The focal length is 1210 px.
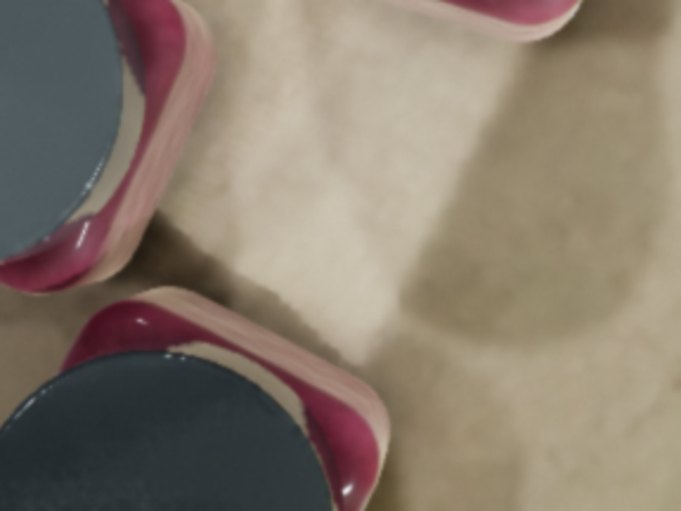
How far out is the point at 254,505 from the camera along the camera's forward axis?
0.924ft

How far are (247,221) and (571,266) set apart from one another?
0.093 metres

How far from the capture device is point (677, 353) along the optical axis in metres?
0.338

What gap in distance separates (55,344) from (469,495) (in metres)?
0.127

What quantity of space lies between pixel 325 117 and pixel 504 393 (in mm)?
94

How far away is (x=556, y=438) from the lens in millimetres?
343

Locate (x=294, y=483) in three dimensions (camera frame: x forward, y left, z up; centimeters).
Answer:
(28.0, 1.0, -5.3)

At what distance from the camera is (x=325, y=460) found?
11.30 inches

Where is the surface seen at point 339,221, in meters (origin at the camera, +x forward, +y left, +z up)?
(0.345, 0.000, 0.010)

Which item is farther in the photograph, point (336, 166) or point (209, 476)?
point (336, 166)

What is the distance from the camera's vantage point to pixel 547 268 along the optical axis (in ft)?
1.116

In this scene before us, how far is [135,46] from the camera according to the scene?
11.55 inches

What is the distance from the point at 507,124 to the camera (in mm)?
339

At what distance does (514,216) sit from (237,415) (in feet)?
0.345

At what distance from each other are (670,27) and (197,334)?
0.507 ft

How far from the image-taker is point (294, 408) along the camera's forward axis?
0.288 meters

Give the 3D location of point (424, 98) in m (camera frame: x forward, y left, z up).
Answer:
(0.341, -0.024, 0.044)

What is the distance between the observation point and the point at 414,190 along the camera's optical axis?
34.3cm

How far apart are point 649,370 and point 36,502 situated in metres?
0.168
